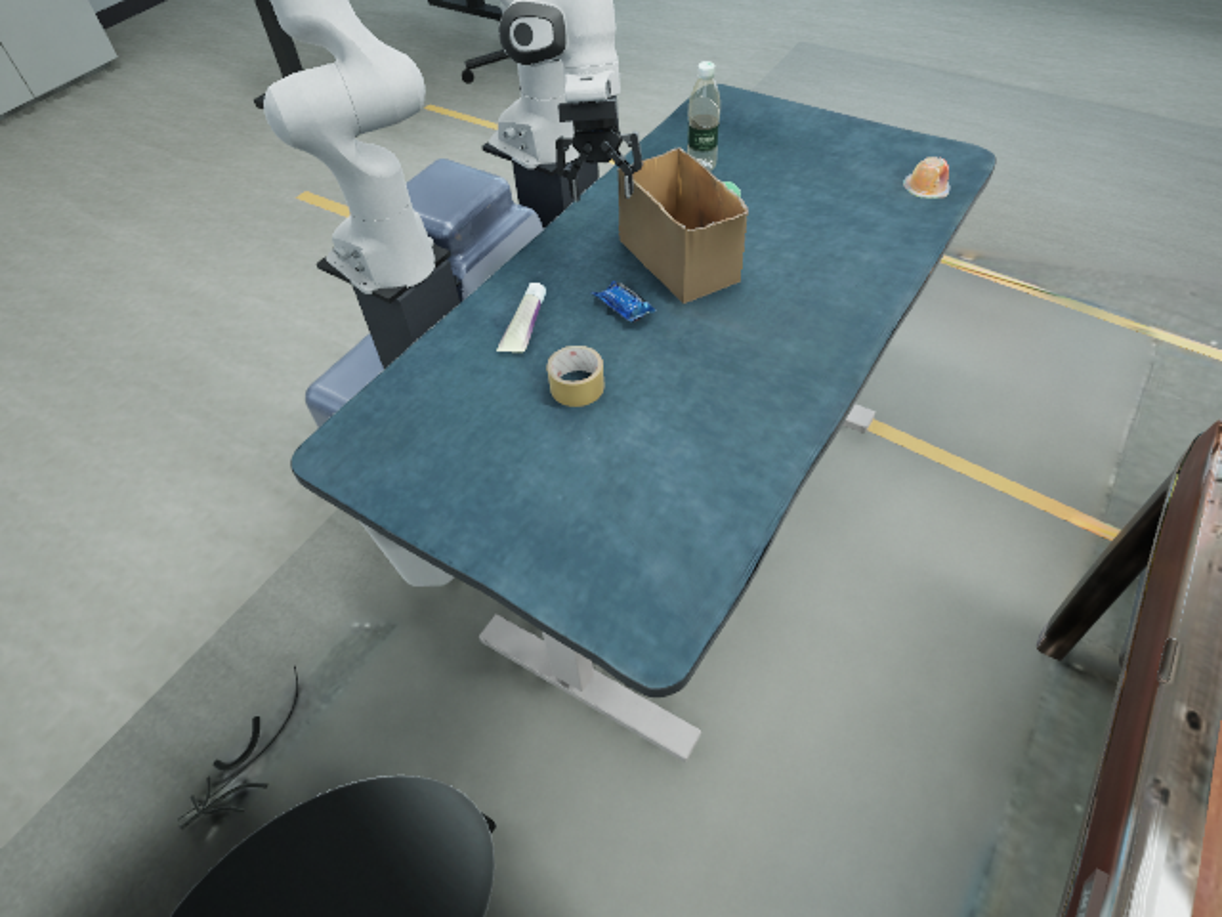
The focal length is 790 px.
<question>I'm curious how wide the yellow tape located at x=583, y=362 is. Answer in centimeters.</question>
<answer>about 9 centimetres</answer>
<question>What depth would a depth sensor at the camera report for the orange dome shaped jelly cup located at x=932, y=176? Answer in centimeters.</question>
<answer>about 159 centimetres</answer>
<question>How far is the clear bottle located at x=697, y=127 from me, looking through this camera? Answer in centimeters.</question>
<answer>about 163 centimetres</answer>
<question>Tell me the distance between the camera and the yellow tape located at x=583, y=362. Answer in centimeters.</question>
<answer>about 133 centimetres</answer>
